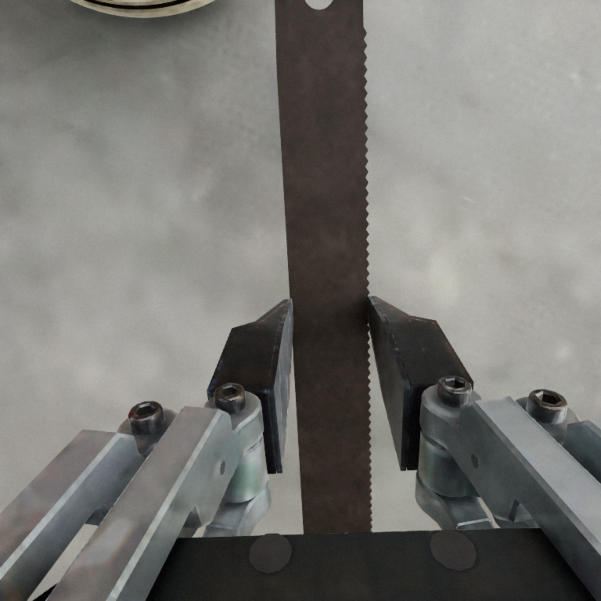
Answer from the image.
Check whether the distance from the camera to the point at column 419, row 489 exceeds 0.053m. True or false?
true
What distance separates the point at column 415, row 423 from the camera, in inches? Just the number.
3.1
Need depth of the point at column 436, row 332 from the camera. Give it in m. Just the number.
0.094
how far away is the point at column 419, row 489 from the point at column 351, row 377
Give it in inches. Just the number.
2.5
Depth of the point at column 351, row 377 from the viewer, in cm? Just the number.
13.9
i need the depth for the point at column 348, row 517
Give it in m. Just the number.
0.152
